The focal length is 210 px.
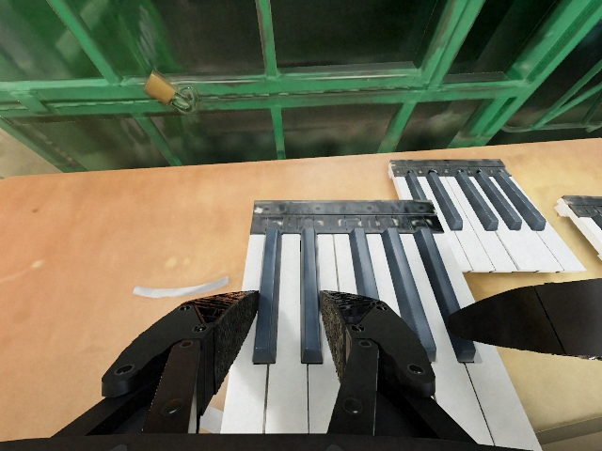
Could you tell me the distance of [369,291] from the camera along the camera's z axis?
14.4 cm

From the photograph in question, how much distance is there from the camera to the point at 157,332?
0.076 metres

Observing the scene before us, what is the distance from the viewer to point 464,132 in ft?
1.451

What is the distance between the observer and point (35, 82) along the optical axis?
315mm

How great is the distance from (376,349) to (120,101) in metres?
0.472

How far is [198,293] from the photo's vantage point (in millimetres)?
249

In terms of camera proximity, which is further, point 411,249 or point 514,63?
point 514,63

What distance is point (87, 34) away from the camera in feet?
0.861

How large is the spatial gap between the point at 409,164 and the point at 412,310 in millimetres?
247

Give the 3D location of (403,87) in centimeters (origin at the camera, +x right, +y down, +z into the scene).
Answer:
(16.8, -22.5, 34.7)

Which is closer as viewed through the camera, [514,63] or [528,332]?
[528,332]

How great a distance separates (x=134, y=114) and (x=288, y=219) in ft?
1.160

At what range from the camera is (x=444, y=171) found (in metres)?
0.309

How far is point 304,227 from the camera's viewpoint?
18.3cm

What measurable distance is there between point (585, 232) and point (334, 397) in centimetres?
37.4

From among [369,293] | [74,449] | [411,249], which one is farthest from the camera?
[411,249]

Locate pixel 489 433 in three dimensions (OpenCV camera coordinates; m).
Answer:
(0.098, 0.108, 0.111)
